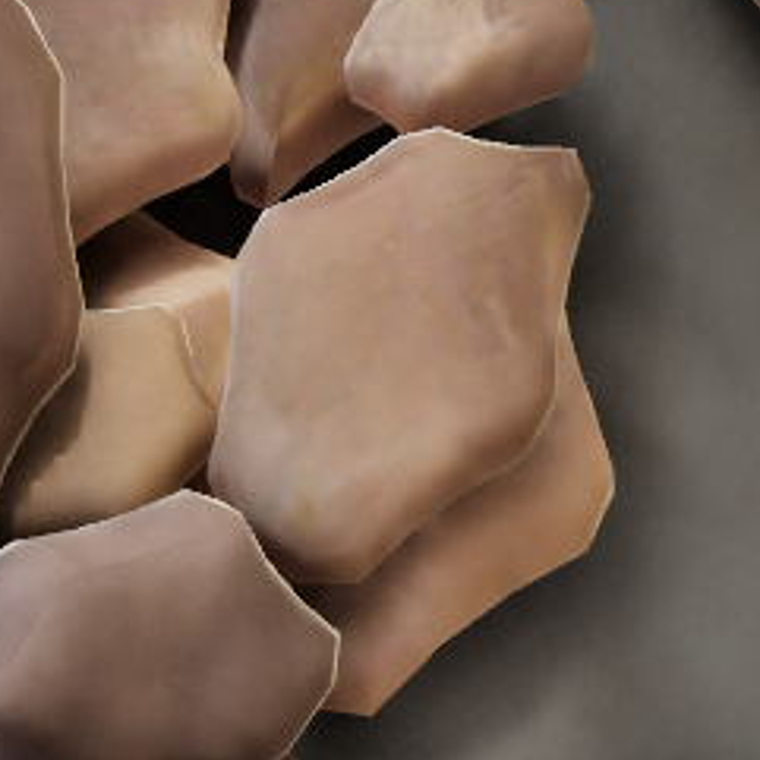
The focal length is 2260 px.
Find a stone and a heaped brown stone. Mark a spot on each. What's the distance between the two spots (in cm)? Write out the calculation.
Stone: at (70, 648), depth ≈ 14.7 cm
Heaped brown stone: at (354, 398), depth ≈ 16.2 cm
Offset across the image ≈ 2.5 cm
Depth offset = 16.2 − 14.7 = 1.5 cm
Distance = √(offset across the image² + depth offset²) = √(2.5² + 1.5²) = 2.9 cm
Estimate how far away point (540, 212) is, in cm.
17.1
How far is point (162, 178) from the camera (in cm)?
18.0
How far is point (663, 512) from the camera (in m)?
0.19
